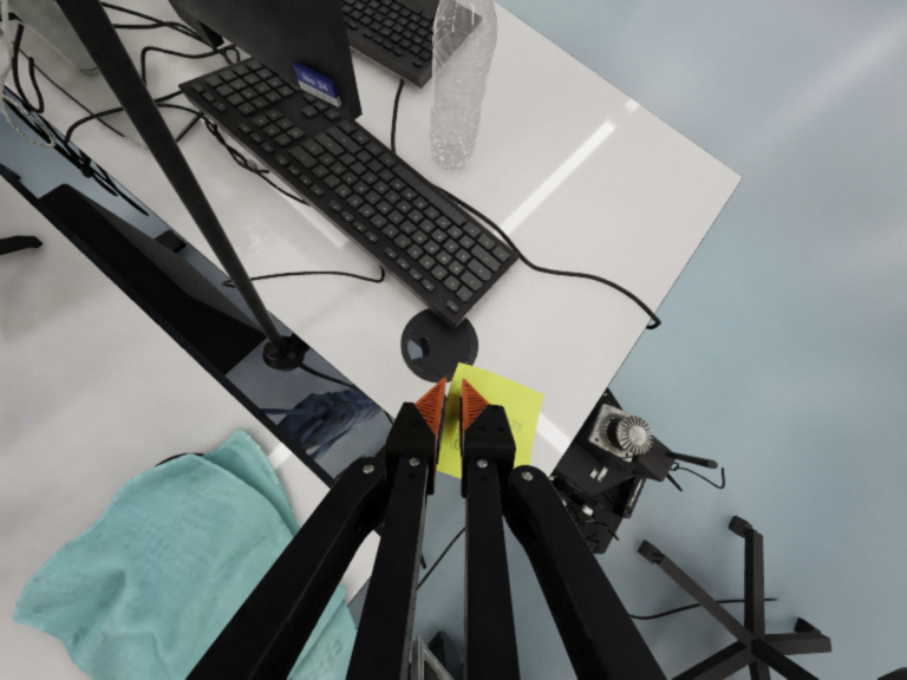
(1) What distance separates the black keyboard at (365, 198) from the camera, in inches?
Solution: Maybe 13.9 inches.
(2) How much lateral travel brings the tool tip in line with the black keyboard at (365, 198), in inches?
Solution: Best guess: 4.4 inches to the left.
(3) What's the approach distance from the fingertips to the clear empty bottle at (459, 32), in inches?
Solution: The clear empty bottle at (459, 32): 6.5 inches.
(4) alignment move for the clear empty bottle at (459, 32), in inches?
Solution: Correction is 0.0 inches to the right and 10.4 inches up.
